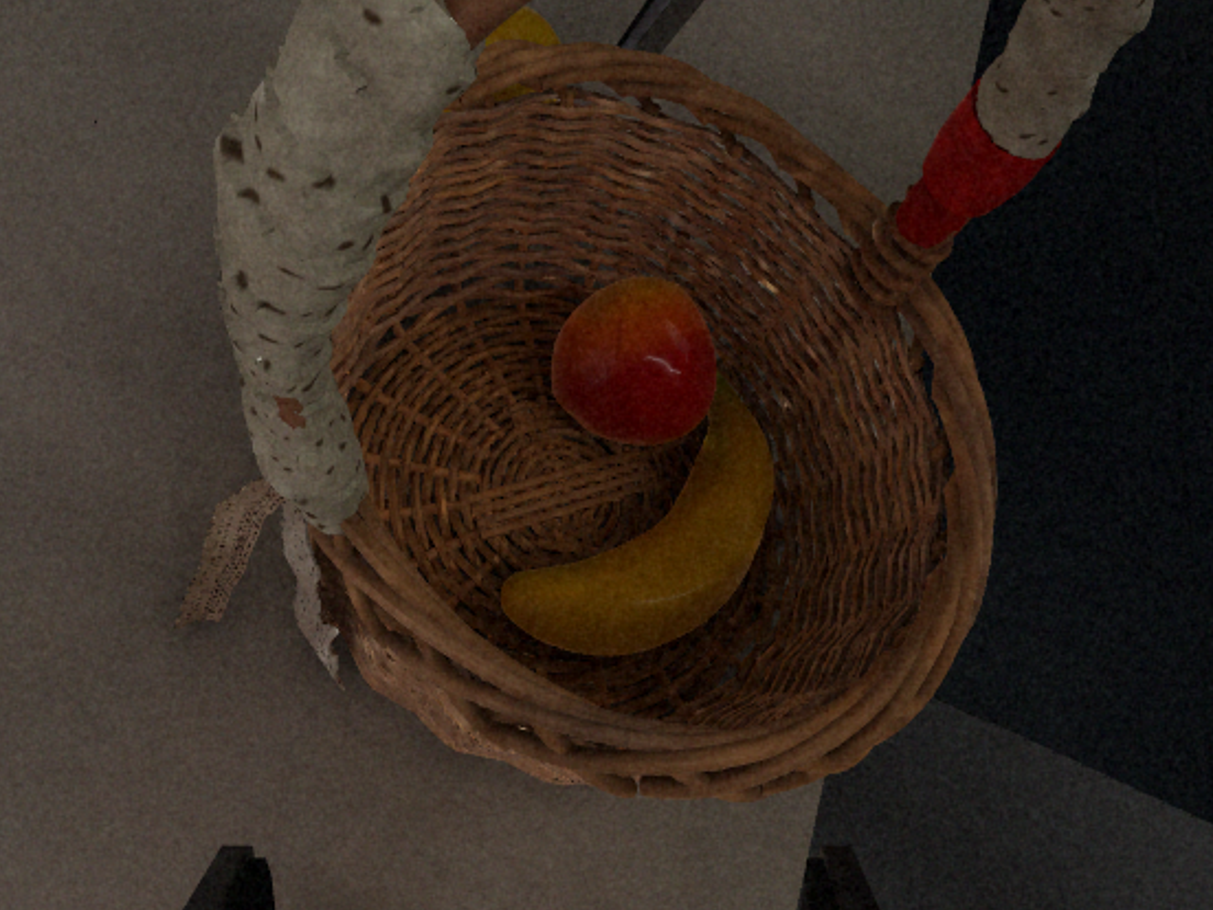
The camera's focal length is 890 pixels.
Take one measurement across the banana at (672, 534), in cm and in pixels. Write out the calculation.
Physical span ≈ 10.0 cm
Opposite edges: (558, 648), (766, 442)
Span in the image = √((766 − 558)² + (648 − 442)²) = 293 px
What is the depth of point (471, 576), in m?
0.29
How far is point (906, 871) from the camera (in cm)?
78.2
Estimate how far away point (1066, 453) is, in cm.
145.9
